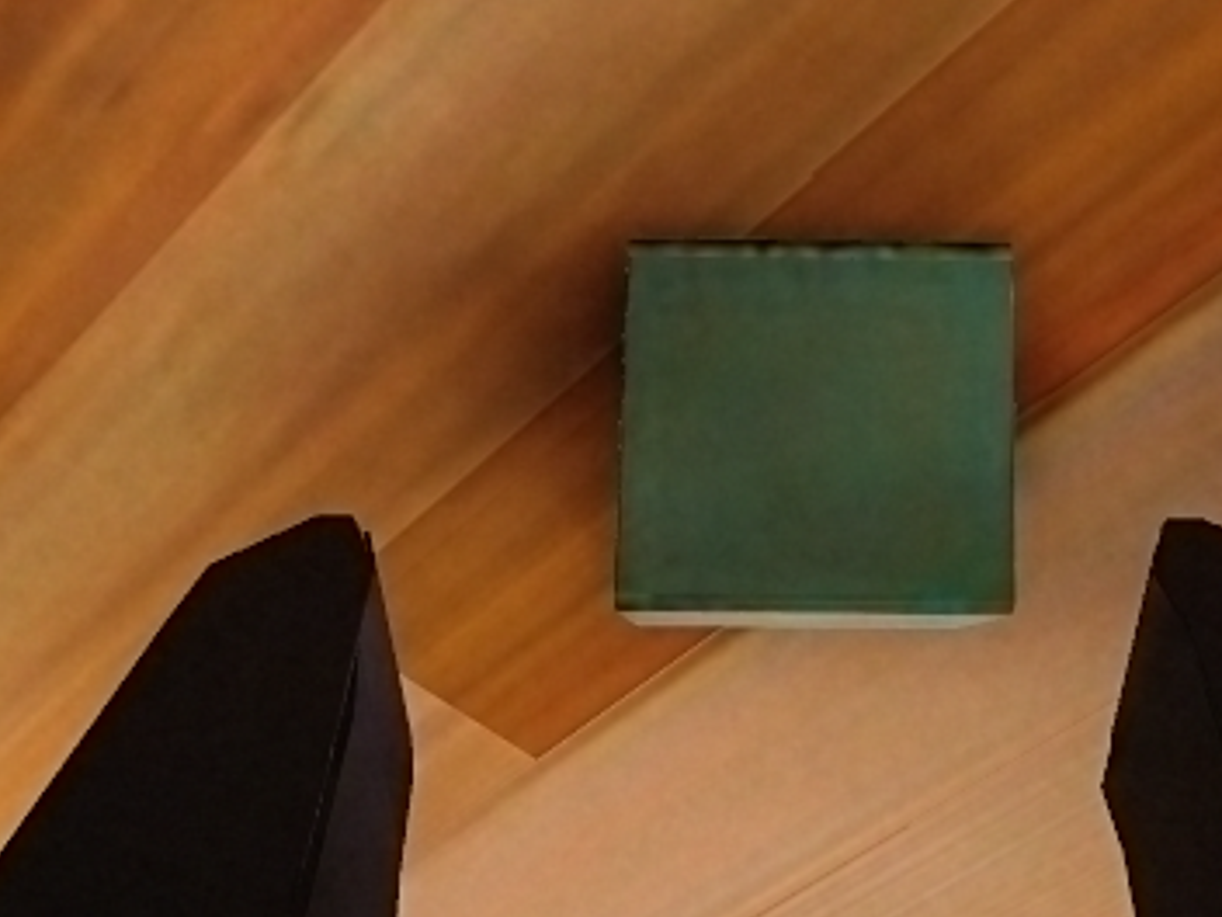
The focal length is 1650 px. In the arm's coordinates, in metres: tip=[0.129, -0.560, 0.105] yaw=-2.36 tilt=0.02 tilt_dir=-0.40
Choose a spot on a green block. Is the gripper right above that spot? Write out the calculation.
Green block: at (827, 463)
Spot straight below the gripper: (763, 560)
Error right in the image ≈ 0.005 m
Error up in the image ≈ 0.005 m
Image right, in the arm's axes = (cos(yaw), sin(yaw)) = (cos(-2.36), sin(-2.36)) = (-0.710, -0.704)
Image up, in the arm's axes = (-sin(yaw), cos(yaw)) = (0.704, -0.710)
Move = error right * image right + error up * image up = 0.005 * (-0.710, -0.704) + 0.005 * (0.704, -0.710) = (0.000, -0.007) m
Goal = tip + move = (0.129, -0.560) + (0.000, -0.007) = (0.129, -0.567) m
Distance to move = sqrt(0.000^2 + (-0.007)^2) = 0.007 m
Lined up (within 0.02 m)? 0.007 < 0.02, so yes
